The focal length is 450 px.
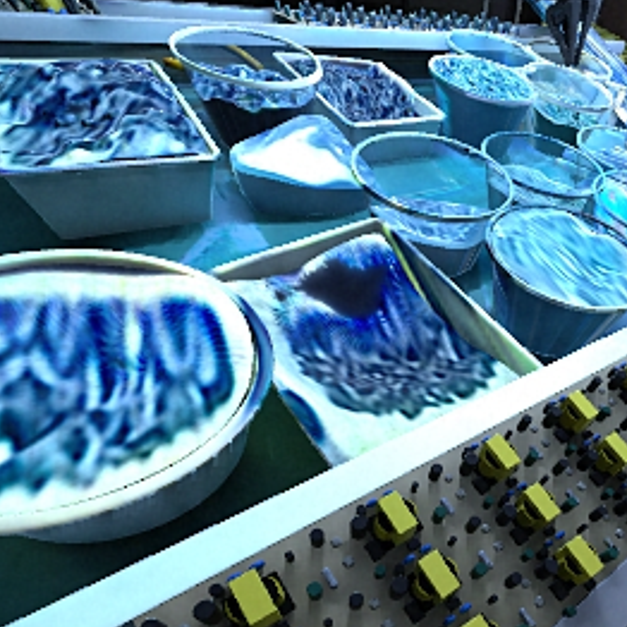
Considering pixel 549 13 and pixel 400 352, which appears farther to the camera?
pixel 549 13

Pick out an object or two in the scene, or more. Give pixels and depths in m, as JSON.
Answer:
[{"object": "cup", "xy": [570, 259], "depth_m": 0.373}, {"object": "oval tub", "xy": [101, 360], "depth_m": 0.329}]

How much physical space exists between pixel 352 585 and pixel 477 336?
0.222 meters

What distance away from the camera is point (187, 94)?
2.569 feet

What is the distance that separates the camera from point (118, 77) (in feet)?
1.906

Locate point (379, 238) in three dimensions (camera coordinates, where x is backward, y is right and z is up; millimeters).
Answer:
(-424, 64, 57)

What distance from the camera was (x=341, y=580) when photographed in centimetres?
19.4

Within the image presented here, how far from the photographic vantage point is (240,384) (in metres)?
0.298

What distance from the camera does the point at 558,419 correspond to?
9.60 inches

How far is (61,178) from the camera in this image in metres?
0.489

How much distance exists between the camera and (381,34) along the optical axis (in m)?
0.798

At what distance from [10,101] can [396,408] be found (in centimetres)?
44.1

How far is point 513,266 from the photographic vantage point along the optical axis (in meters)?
0.359

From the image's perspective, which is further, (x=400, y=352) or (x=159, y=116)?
(x=159, y=116)

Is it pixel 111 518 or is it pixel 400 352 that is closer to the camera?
pixel 111 518

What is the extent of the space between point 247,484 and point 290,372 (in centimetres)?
8.0

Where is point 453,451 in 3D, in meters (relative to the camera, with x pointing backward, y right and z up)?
(-0.237, 0.077, -0.078)

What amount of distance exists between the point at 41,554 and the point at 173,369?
0.123 m
